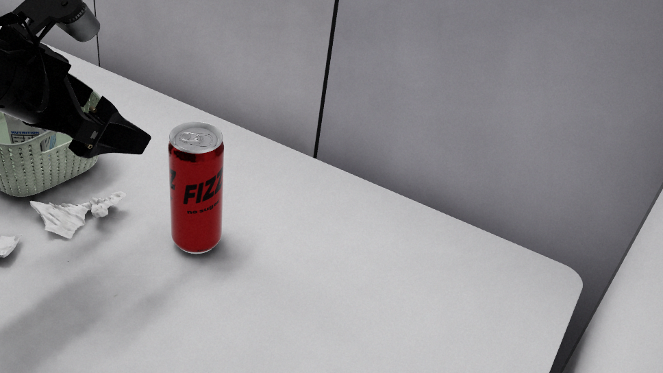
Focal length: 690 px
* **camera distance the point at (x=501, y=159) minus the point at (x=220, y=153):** 13 centimeters.
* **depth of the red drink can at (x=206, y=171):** 70 centimeters.
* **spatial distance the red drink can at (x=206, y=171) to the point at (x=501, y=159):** 36 centimeters.
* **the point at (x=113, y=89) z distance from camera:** 103 centimeters.
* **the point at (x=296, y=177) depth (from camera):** 91 centimeters.
